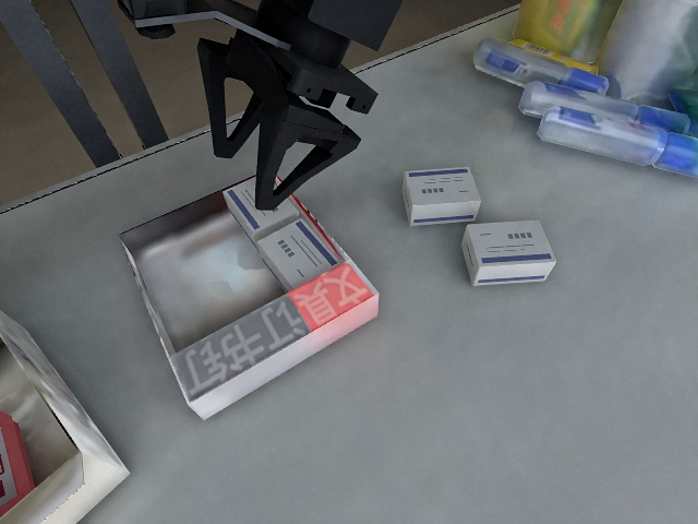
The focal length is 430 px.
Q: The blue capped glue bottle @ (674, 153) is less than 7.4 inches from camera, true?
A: no
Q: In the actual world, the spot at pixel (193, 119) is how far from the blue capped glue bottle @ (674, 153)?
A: 75.3 inches
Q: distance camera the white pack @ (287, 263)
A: 11.7 inches
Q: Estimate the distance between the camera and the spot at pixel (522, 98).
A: 16.3 inches
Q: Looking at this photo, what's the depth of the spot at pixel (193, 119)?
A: 75.6 inches
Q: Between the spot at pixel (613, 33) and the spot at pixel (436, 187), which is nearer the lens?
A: the spot at pixel (436, 187)
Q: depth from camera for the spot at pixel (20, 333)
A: 11.0 inches
